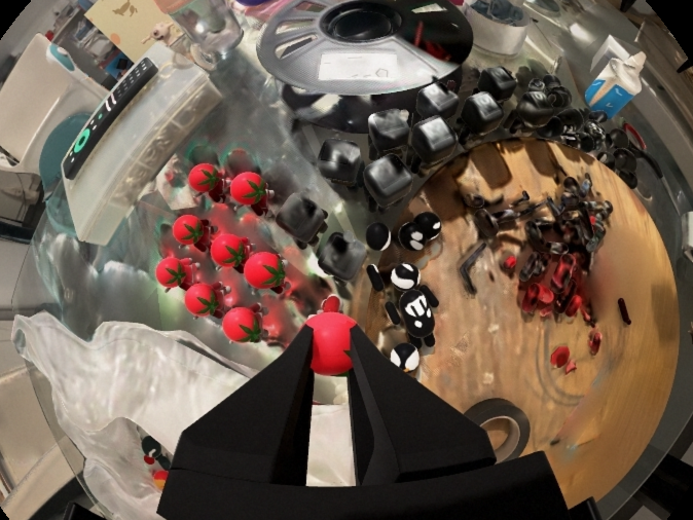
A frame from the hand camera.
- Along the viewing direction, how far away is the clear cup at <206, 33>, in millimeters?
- 239 mm
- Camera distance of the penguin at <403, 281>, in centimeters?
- 18.3 cm
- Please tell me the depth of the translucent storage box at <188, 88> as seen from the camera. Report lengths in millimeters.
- 222 mm
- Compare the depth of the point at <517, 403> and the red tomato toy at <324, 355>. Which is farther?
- the point at <517, 403>
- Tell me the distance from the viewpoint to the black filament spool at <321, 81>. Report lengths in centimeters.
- 18.8 cm
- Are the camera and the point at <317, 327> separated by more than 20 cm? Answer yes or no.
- no
